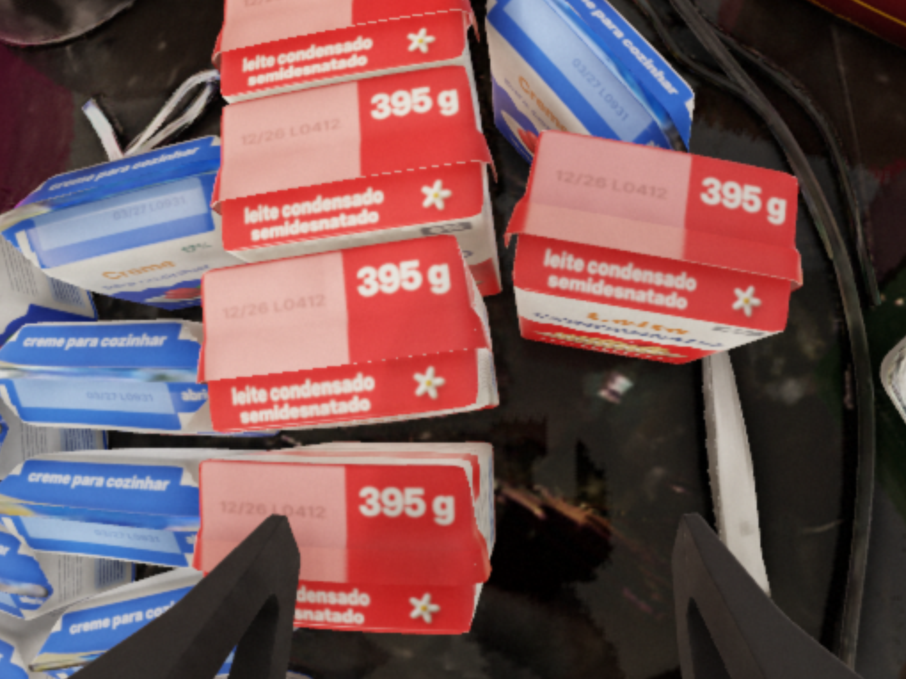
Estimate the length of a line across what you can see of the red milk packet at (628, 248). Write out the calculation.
Actual size ≈ 7.0 cm
Opposite edges: (506, 228), (802, 278)
Size in the image = √((802 - 506)² + (278 - 228)²) = 300 px
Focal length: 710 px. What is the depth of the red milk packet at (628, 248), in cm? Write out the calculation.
Distance = focal length · actual size / size in the image = 710 · 7.0 / 300 = 16.6 cm
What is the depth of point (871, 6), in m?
0.268
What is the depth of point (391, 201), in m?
0.165
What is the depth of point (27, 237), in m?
0.183
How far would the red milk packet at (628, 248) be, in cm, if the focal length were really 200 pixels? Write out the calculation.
Distance = focal length · actual size / size in the image = 200 · 7.0 / 300 = 4.7 cm
